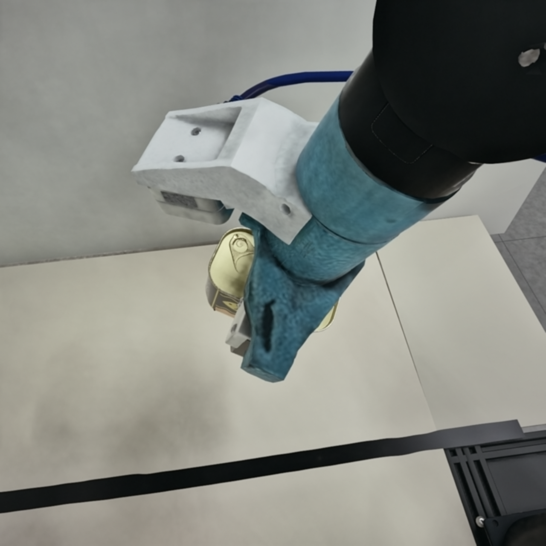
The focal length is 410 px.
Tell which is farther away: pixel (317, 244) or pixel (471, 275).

pixel (471, 275)

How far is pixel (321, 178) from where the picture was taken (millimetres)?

158 mm

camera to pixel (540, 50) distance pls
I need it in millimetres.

90 mm

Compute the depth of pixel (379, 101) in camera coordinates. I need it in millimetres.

123 mm

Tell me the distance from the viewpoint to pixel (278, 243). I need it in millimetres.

215 mm

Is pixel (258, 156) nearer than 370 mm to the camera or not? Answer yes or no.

yes

